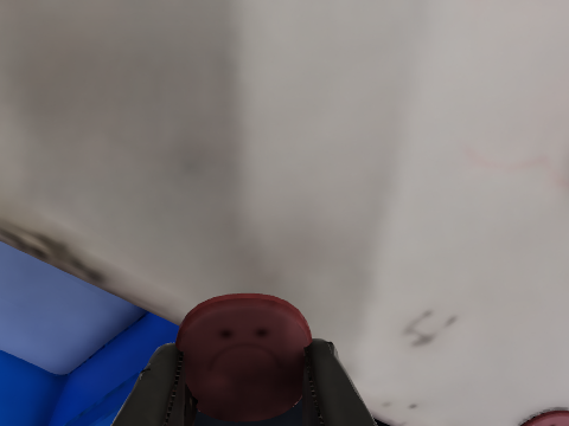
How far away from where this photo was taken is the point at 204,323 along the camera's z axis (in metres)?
0.090

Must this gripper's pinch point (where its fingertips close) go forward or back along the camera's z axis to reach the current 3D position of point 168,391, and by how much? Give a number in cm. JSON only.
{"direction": "back", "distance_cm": 1.8}

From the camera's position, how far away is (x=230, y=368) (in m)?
0.098

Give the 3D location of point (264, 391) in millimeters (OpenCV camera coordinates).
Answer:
(-4, 33, 103)

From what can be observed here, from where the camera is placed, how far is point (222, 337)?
0.303 feet

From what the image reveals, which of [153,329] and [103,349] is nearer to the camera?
[153,329]

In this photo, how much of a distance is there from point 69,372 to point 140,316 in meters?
0.104

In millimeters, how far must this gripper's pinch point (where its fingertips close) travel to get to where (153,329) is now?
358

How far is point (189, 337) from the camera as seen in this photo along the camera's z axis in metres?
0.092

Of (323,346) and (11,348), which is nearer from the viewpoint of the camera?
(323,346)

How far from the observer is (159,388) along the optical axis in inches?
3.29

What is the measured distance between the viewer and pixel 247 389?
0.102 metres

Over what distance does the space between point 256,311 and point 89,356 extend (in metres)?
0.457

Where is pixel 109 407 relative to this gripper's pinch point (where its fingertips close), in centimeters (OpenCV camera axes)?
(-12.5, 12.0, 31.8)

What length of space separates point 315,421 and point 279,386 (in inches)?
0.86

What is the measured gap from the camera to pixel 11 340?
0.478 m

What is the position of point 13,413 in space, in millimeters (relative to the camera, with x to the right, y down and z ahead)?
(-229, 170, 470)

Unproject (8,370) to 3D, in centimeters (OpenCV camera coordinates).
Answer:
(-24.0, 13.8, 48.3)

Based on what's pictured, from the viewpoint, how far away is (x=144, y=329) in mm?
452

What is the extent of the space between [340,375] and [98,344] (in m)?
0.446

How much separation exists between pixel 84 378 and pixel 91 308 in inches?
2.69

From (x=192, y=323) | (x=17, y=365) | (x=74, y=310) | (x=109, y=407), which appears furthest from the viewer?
(x=17, y=365)

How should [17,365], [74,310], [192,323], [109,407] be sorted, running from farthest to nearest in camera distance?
[17,365] → [74,310] → [109,407] → [192,323]

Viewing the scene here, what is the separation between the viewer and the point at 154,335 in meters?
0.431

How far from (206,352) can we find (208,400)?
0.014 m

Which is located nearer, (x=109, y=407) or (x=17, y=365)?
(x=109, y=407)
